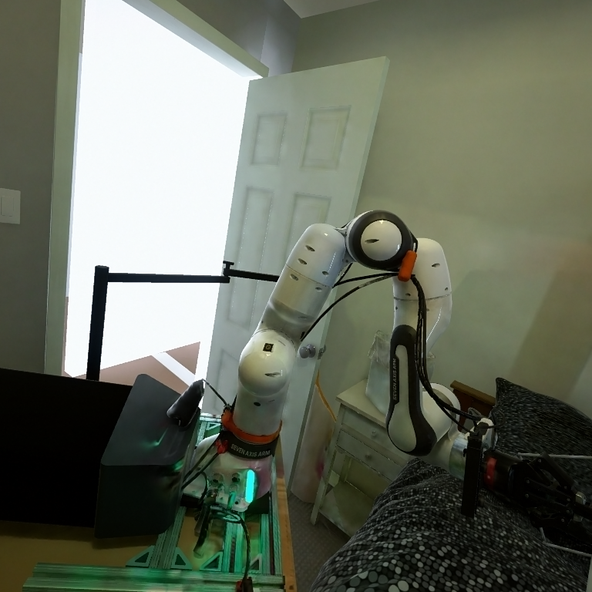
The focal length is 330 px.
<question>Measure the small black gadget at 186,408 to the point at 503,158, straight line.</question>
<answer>about 142.2 cm</answer>
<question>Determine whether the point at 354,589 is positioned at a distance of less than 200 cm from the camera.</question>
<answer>yes</answer>
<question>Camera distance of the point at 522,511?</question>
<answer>about 89.4 cm</answer>
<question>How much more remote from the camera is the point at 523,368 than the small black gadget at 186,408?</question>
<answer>about 55.0 cm</answer>
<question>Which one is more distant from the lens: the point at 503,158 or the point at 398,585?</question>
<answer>the point at 503,158</answer>
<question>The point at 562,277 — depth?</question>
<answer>about 118.8 cm</answer>
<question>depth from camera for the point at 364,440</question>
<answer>about 139.0 cm</answer>
